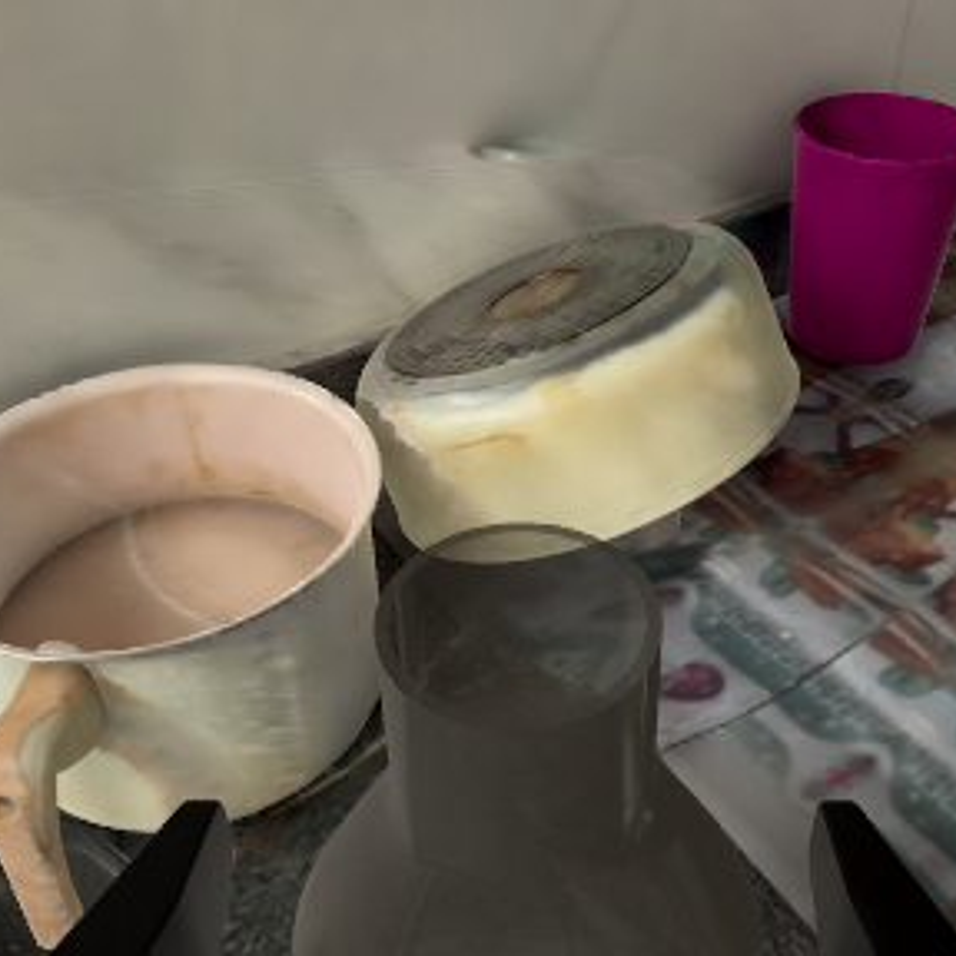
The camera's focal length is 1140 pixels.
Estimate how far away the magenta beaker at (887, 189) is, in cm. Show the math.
True size ≈ 15.9 cm
Edge pixels: (880, 364), (891, 92)
Size in the image = sqrt((891 - 880)^2 + (364 - 92)^2) = 272 px
Distance = focal length * true size / size in the image = 1140 * 15.9 / 272 = 66.6 cm
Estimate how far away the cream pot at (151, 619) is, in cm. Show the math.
True size ≈ 19.0 cm
Edge pixels: (90, 378), (243, 816)
Size in the image = sqrt((243 - 90)^2 + (816 - 378)^2) = 464 px
Distance = focal length * true size / size in the image = 1140 * 19.0 / 464 = 46.7 cm
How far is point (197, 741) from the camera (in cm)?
39.3
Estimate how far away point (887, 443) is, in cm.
62.3
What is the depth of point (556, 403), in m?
0.429
